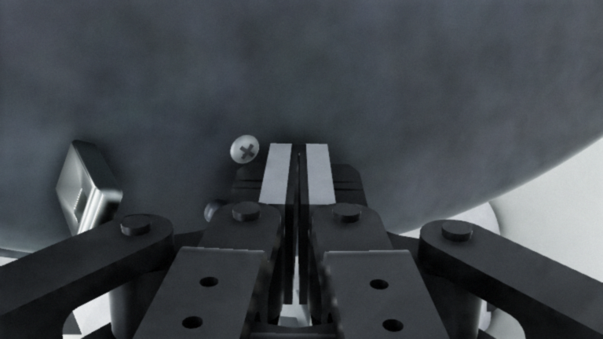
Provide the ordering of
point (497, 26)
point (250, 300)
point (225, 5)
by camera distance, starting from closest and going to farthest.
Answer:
point (250, 300)
point (225, 5)
point (497, 26)

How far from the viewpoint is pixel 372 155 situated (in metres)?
0.17

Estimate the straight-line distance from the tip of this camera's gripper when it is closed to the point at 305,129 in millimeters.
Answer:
17

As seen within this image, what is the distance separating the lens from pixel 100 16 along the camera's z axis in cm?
12.7

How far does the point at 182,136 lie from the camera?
14.6cm

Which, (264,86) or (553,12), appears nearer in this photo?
(264,86)

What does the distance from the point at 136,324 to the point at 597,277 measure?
50.9 cm

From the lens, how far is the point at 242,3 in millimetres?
140

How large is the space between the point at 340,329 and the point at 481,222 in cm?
55.8

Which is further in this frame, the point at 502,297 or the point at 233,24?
the point at 233,24

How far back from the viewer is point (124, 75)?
134 millimetres

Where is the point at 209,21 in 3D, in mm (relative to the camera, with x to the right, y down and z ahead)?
(-20, -31, 138)

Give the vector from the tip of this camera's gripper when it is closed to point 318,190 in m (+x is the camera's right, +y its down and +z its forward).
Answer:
(0.004, -0.001, -0.026)

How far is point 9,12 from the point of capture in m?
0.12

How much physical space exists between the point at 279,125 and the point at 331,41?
2.4cm

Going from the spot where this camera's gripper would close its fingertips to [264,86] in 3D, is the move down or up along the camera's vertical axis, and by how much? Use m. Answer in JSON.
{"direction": "up", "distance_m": 0.025}

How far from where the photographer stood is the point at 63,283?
0.09 m

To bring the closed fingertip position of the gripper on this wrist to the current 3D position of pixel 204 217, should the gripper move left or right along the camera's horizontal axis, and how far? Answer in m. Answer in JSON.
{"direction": "left", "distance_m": 0.023}

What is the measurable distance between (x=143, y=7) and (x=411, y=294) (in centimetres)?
8.2

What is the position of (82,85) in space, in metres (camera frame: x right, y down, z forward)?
(-0.044, -0.017, 0.131)

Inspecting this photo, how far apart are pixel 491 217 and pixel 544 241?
0.06 metres

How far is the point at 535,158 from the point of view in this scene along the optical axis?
208 millimetres

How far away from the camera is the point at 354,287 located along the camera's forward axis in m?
0.08

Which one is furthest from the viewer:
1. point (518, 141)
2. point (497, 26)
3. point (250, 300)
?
point (518, 141)

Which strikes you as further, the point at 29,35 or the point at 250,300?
the point at 29,35

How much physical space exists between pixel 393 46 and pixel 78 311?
29.5 centimetres

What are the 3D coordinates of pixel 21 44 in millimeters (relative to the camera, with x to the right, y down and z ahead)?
(-53, -24, 123)
